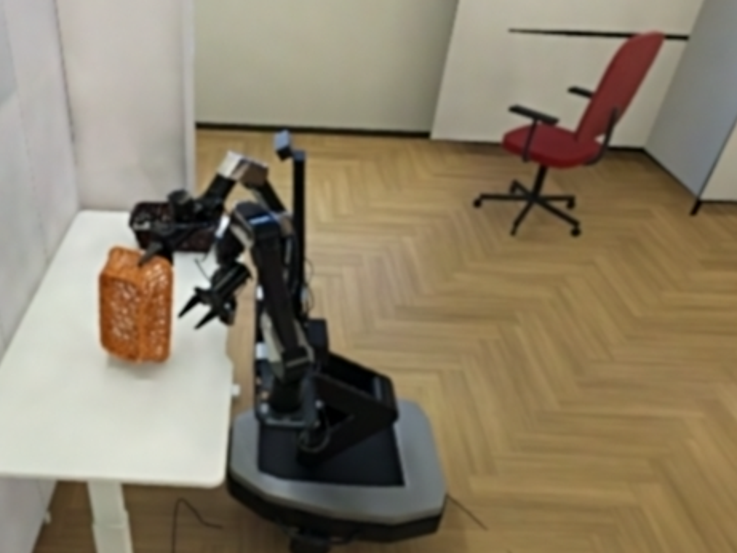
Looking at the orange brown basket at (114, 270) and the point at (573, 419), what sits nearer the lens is the orange brown basket at (114, 270).
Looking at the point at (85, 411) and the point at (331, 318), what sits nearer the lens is the point at (85, 411).
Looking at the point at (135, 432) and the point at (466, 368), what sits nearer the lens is the point at (135, 432).
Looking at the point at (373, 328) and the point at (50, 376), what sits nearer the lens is the point at (50, 376).
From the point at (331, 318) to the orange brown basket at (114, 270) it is 1.77 metres.
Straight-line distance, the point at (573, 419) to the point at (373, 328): 0.93 metres.
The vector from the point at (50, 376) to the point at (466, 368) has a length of 1.92 metres.
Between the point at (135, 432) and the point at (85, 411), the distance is 0.14 metres.
